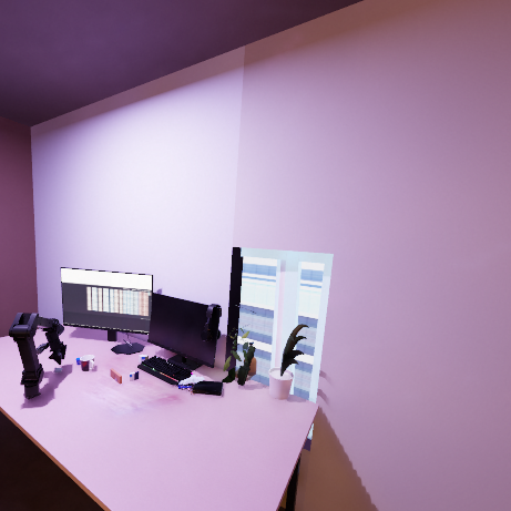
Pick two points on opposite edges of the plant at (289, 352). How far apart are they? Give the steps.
Real size ≈ 44.5 cm
Endpoints: (273, 397), (301, 323)
Size in the image = √((301 - 273)² + (397 - 323)²) = 79 px
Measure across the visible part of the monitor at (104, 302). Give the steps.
Real size ≈ 47.5 cm
Endpoints: (102, 330), (107, 270)
Size in the image = √((107 - 102)² + (330 - 270)²) = 60 px
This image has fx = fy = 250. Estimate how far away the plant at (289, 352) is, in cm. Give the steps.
Depth = focal length × real size / size in the image = 250 × 44.5 / 79 = 140.8 cm
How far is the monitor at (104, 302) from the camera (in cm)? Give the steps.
Depth = focal length × real size / size in the image = 250 × 47.5 / 60 = 197.9 cm
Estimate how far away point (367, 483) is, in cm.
128.8
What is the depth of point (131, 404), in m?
1.280
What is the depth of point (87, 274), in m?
1.902
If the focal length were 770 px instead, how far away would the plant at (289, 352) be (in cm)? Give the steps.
Depth = focal length × real size / size in the image = 770 × 44.5 / 79 = 433.7 cm
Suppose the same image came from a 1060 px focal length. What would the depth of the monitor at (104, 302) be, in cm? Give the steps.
Depth = focal length × real size / size in the image = 1060 × 47.5 / 60 = 839.2 cm
